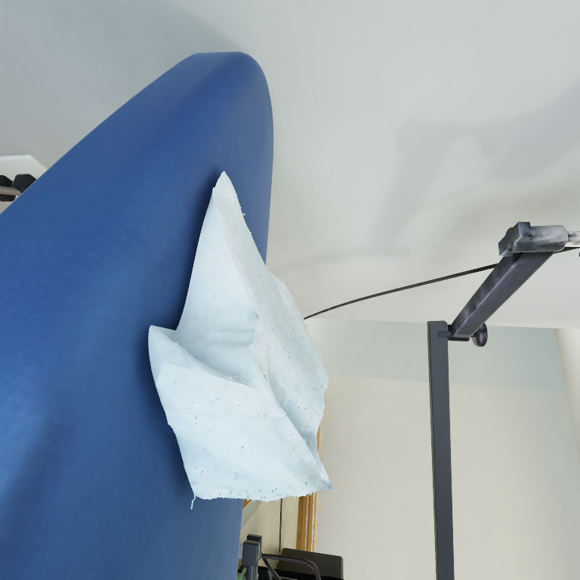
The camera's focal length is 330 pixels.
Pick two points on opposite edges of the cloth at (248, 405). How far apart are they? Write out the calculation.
Actual size ≈ 11.4 cm
Edge pixels: (199, 237), (276, 501)
Size in the image = √((276 − 199)² + (501 − 237)²) = 275 px
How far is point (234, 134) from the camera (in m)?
0.19
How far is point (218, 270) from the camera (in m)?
0.14
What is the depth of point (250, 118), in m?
0.22
